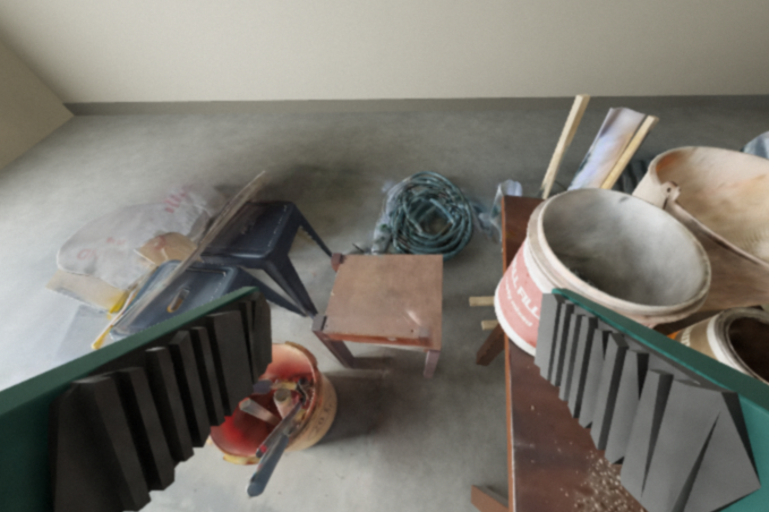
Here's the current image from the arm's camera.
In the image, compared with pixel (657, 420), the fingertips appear higher.
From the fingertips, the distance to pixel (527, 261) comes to 0.291 m.
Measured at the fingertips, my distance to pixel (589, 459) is 0.407 m.
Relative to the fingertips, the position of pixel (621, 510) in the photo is lower.
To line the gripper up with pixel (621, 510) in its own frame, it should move 0.246 m right and 0.309 m down.
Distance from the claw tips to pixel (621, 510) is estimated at 0.426 m.
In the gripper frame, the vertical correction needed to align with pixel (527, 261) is 0.031 m down.
